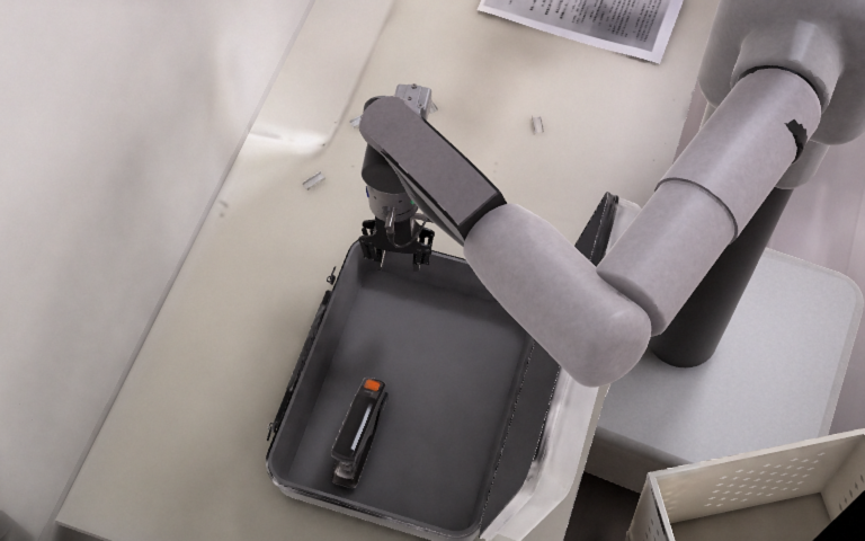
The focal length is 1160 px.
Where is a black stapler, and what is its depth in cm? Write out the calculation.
Pixel: (355, 423)
Edges: (338, 484), (376, 378)
Apparent size = sqrt((376 - 338)^2 + (484 - 378)^2) = 113 px
Physical size ≈ 13.8 cm
Depth = focal length * physical size / apparent size = 1160 * 13.8 / 113 = 141.7 cm
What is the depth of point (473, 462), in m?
1.45
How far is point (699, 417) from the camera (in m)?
2.00
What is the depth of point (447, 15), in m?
1.79
